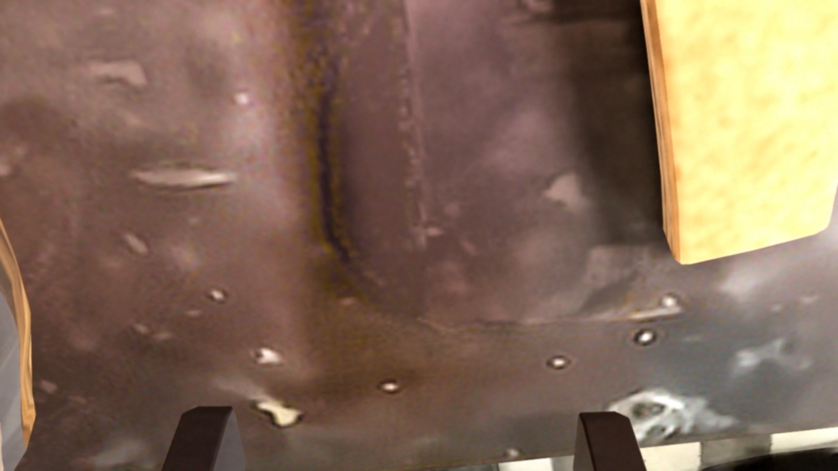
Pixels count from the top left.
| the spot at pixel 46,174 left/right of gripper | left |
| fingertip plane to the spot at pixel 791,314 | 3 inches |
| the spot at pixel 610,257 left or right of hand | right |
